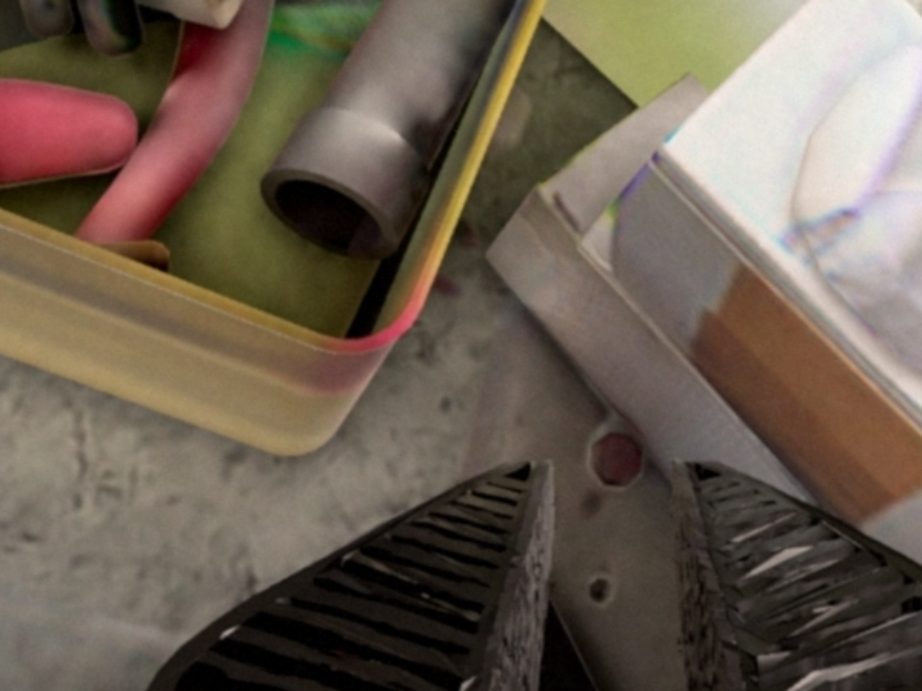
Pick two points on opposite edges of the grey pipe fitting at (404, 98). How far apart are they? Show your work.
Actual span ≈ 2.4 cm
Edges: (346, 61), (450, 127)
Apparent span = √((450 − 346)² + (127 − 61)²) = 123 px
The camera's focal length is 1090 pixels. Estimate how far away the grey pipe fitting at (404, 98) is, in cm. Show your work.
Distance = focal length × actual span ÷ apparent span = 1090 × 2.4 ÷ 123 = 21.3 cm
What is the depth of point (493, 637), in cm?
8.9
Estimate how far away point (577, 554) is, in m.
0.252
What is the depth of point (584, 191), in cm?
23.5
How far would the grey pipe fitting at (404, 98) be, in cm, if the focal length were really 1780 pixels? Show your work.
Distance = focal length × actual span ÷ apparent span = 1780 × 2.4 ÷ 123 = 34.7 cm
